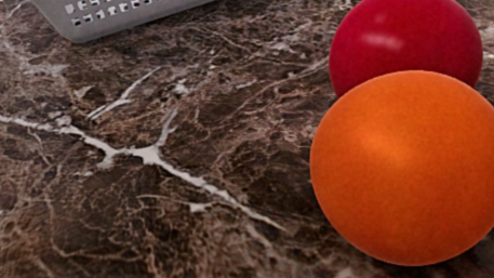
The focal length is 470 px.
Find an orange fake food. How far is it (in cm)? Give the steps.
Pixel: (381, 172)
Endpoints: (342, 96), (483, 236)
Size in the image = √((483 − 342)² + (236 − 96)²) = 199 px
Actual size ≈ 6.9 cm
Depth = focal length × actual size ÷ size in the image = 470 × 6.9 ÷ 199 = 16.3 cm
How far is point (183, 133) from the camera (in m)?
0.293
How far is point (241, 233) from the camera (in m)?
0.227
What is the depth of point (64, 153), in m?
0.303
